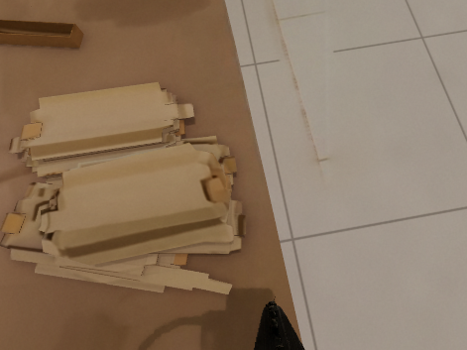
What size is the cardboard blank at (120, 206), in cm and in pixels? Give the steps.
Actual size: about 18.3 cm
Opposite edges: (40, 220), (227, 189)
Size in pixels = sqrt((227 - 40)^2 + (220 - 189)^2) = 190 px
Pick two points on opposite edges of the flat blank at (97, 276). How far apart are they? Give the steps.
Actual size: about 13.3 cm
Opposite edges: (35, 267), (164, 287)
Size in pixels = sqrt((164 - 35)^2 + (287 - 267)^2) = 131 px
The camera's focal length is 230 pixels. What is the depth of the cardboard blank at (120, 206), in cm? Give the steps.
Distance from the camera = focal length * actual size / size in pixels = 230 * 18.3 / 190 = 22.2 cm
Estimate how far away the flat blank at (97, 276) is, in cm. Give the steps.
Distance from the camera = focal length * actual size / size in pixels = 230 * 13.3 / 131 = 23.4 cm
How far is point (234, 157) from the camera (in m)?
0.248
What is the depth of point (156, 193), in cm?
23.0
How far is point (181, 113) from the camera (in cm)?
26.0
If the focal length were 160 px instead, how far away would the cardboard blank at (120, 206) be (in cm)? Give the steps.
Distance from the camera = focal length * actual size / size in pixels = 160 * 18.3 / 190 = 15.4 cm
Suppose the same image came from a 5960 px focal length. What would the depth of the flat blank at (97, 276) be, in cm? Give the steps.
Distance from the camera = focal length * actual size / size in pixels = 5960 * 13.3 / 131 = 605.1 cm
